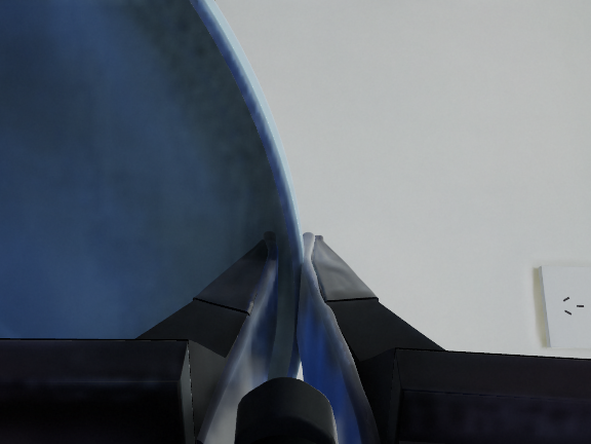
How far is point (558, 54) from me, looking through this camera?
approx. 73.5 centimeters
Please report the distance between the lens and point (530, 399).
approx. 5.4 centimeters
Does point (471, 17) lie beyond 200 centimeters of the camera? (Y/N)
N
Tell me how far into the scene point (379, 115) sits, measured from the camera.
approx. 70.5 centimeters
How far does the camera sit from point (297, 42)?
approx. 73.5 centimeters
